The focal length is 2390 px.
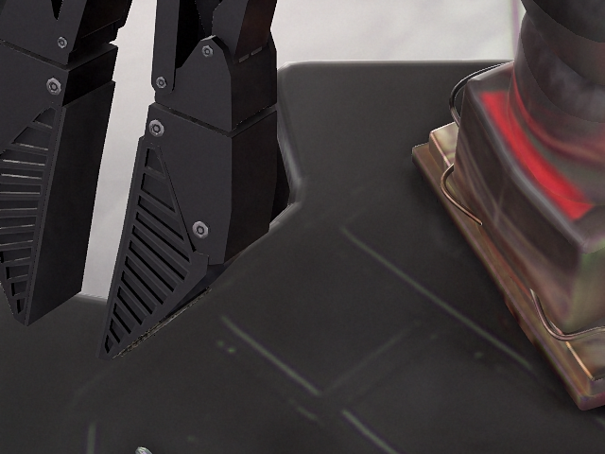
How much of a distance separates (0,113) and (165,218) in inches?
2.07

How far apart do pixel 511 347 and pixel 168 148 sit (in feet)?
0.572

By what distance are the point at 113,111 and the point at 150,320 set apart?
3.923 ft

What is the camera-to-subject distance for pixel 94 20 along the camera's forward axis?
603mm

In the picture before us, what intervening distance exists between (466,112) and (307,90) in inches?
3.49

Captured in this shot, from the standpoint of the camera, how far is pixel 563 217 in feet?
2.279

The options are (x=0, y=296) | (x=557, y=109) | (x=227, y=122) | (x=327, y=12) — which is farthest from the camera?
(x=327, y=12)

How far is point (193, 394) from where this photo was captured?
718mm

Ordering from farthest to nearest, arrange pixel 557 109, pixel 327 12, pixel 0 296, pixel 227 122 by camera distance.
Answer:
pixel 327 12 → pixel 0 296 → pixel 557 109 → pixel 227 122

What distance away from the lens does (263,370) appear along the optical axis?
725mm

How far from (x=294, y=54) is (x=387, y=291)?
1109 mm

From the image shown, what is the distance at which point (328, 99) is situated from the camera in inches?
31.72

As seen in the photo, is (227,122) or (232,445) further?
(232,445)

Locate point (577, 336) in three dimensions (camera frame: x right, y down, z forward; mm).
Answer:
(81, 32, 708)

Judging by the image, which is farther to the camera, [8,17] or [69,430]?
[69,430]

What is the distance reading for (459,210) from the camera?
0.760 meters

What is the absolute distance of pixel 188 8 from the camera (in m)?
0.586

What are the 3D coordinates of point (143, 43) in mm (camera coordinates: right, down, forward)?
(-124, -143, 1854)

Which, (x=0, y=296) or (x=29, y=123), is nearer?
(x=29, y=123)

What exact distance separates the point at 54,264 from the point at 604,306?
6.89 inches

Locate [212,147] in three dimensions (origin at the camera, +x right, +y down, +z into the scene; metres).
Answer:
(-0.022, -0.020, 0.591)

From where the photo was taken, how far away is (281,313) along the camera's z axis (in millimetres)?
740

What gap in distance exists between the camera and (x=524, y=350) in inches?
28.72
